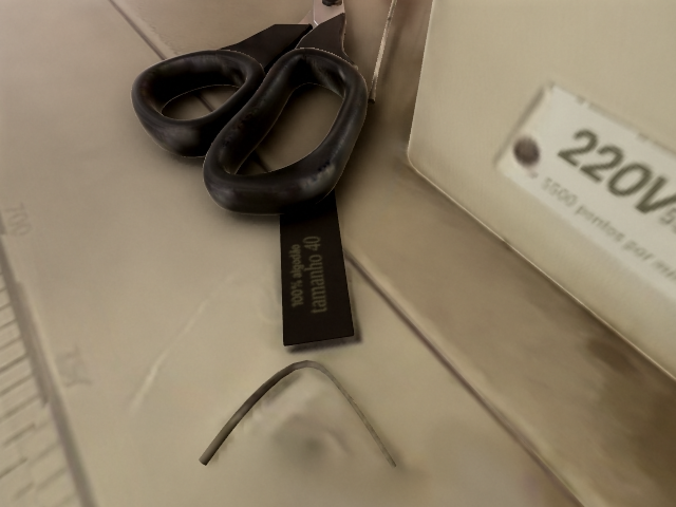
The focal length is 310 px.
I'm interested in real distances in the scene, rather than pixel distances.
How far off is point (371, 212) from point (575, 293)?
0.056 meters

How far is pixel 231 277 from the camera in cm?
7.9

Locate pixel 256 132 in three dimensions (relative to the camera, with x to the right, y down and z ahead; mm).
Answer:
(-25, -37, 95)

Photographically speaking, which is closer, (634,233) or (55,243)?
(634,233)

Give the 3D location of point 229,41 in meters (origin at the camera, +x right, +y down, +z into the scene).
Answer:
(-0.048, -0.093, 0.136)

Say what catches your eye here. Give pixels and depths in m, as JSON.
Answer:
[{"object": "black handled scissors", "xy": [259, 57], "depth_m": 0.112}, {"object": "black tag", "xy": [321, 259], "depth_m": 0.080}]

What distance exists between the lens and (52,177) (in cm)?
9.4

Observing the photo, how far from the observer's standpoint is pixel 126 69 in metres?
0.124

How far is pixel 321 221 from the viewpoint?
8.6 centimetres

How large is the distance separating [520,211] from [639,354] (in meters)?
0.042

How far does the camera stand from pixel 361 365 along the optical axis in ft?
0.226

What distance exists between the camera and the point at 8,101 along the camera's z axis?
0.112m

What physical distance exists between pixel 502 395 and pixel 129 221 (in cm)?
10.4

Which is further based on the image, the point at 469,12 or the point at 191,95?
the point at 191,95

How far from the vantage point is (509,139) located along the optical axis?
0.071 meters

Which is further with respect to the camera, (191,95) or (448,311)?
(191,95)

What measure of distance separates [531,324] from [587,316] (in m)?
0.015

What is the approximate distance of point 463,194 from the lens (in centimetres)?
8.9
